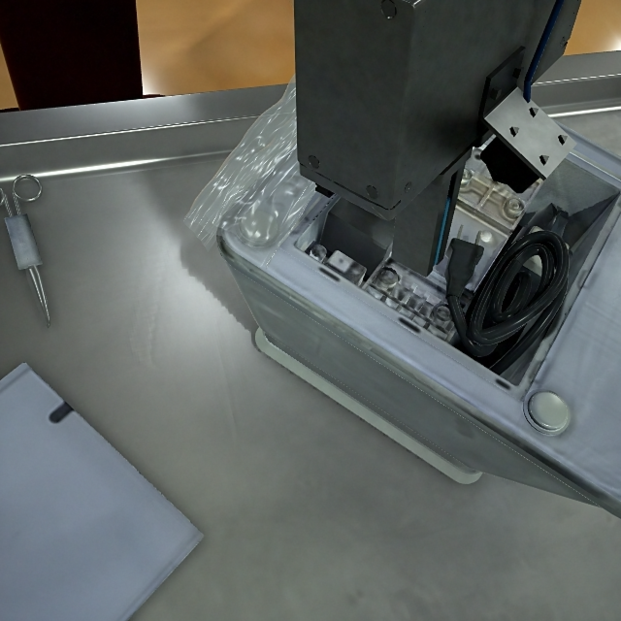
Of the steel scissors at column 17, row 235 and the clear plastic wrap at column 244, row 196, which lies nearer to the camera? clear plastic wrap
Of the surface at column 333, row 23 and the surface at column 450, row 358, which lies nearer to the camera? surface at column 333, row 23
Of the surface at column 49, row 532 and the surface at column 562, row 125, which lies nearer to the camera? surface at column 49, row 532
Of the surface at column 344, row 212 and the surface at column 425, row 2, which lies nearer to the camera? surface at column 425, row 2
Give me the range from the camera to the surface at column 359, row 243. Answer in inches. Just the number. 17.7
